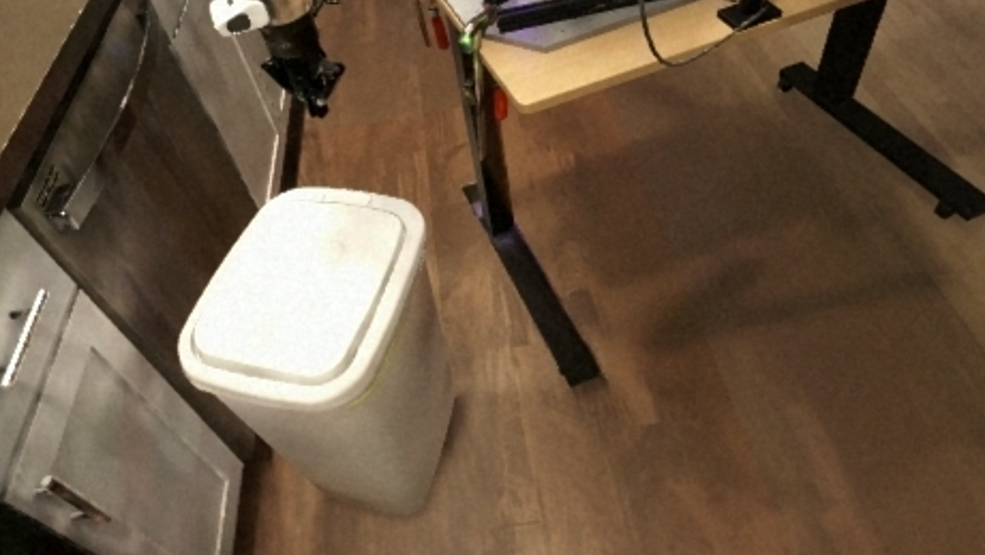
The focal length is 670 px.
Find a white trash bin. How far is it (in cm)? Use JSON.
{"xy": [317, 352], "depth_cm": 93.6}
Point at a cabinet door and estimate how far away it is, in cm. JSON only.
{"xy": [247, 125], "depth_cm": 174.2}
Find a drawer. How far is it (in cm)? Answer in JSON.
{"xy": [13, 275], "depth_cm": 80.0}
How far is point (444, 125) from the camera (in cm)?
217.6
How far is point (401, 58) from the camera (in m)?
2.473
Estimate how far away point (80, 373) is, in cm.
89.0
